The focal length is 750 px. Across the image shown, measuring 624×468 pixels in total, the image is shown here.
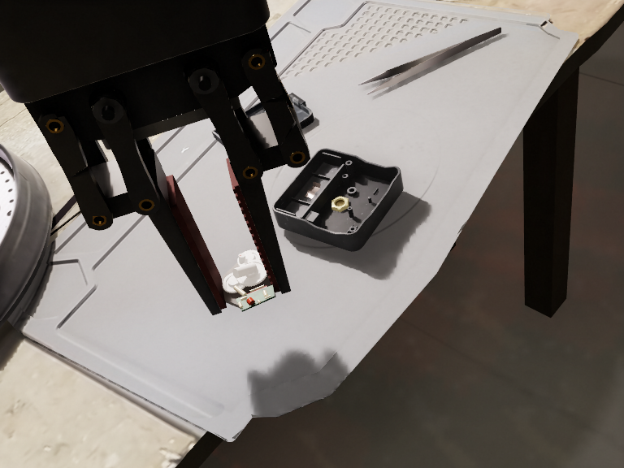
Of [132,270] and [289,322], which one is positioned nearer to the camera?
[289,322]

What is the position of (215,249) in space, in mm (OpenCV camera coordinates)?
(-55, 9, 427)

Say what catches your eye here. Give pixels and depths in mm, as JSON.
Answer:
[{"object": "steel tweezers", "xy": [415, 67], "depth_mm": 495}, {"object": "dark grey plastic housing", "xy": [342, 213], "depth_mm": 418}]

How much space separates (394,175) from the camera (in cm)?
42.1

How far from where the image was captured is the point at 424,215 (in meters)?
0.411

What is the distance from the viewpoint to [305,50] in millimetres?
548

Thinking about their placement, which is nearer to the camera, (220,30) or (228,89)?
(220,30)

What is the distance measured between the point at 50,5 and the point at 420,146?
0.267 m

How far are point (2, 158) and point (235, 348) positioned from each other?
23.4cm

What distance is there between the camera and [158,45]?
24.3cm

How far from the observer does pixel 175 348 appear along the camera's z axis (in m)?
0.384

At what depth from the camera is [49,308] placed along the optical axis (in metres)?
0.423

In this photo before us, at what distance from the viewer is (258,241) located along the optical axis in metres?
0.327

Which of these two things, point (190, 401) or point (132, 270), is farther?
point (132, 270)

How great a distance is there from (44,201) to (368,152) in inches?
8.03

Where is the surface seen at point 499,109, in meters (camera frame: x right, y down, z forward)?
(0.115, -0.077, 0.458)

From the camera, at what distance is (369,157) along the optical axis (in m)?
0.453

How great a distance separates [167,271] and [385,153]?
0.148 meters
